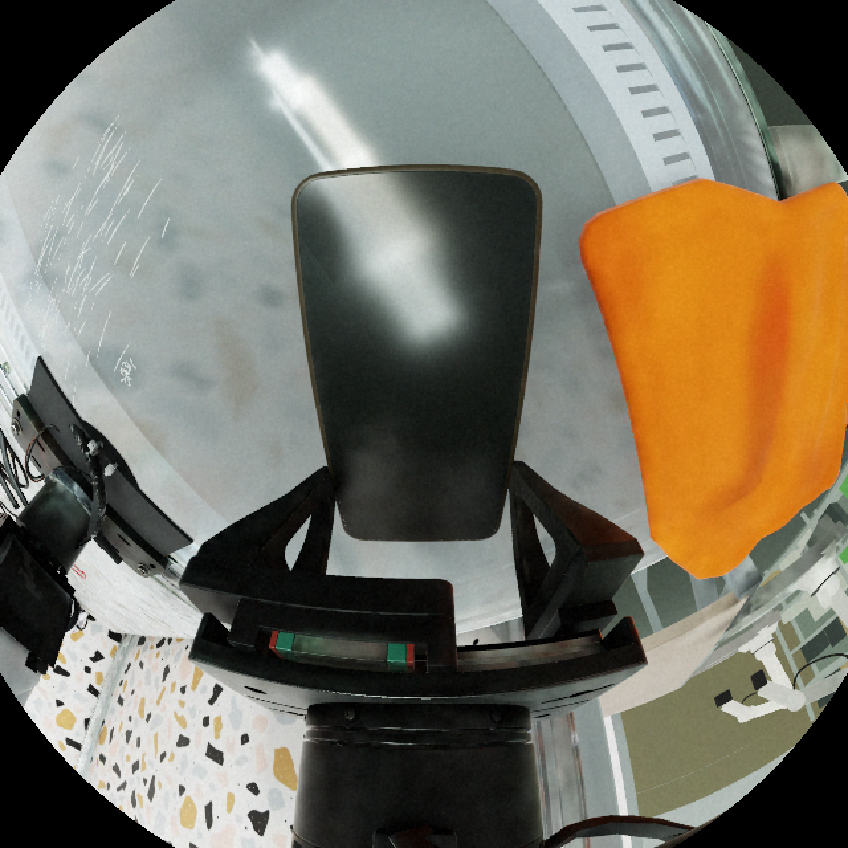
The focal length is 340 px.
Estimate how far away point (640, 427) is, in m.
0.135
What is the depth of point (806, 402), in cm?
12.5
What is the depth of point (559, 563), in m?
0.087
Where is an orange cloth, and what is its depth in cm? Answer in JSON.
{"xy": [757, 419], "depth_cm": 13.3}
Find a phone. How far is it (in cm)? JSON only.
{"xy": [440, 301], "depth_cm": 9.9}
